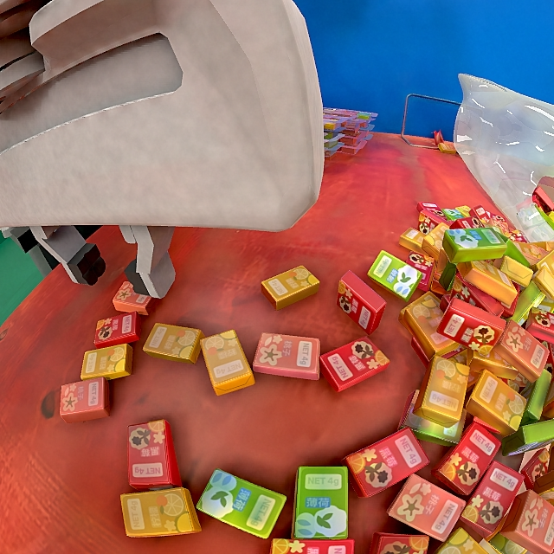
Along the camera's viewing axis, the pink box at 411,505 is 0.062 m out.
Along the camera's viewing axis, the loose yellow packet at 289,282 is 0.142 m out.
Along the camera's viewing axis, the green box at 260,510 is 0.066 m out.
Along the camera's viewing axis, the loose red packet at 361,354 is 0.108 m out.
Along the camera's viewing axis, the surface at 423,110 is 0.351 m out.
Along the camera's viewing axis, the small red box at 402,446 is 0.078 m out.
